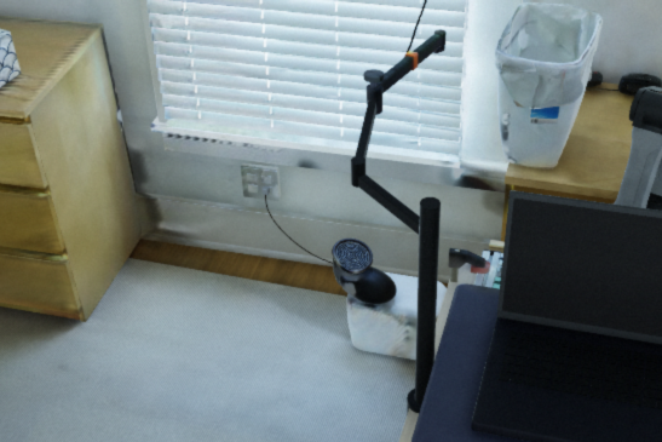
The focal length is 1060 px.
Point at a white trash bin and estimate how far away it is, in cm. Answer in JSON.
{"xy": [546, 47], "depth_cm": 247.0}
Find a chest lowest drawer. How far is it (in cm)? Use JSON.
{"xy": [42, 274], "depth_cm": 308.3}
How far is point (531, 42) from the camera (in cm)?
247.0
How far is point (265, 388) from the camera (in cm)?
295.5
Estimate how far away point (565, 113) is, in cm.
228.4
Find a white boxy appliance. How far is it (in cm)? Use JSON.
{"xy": [391, 332], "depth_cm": 295.7}
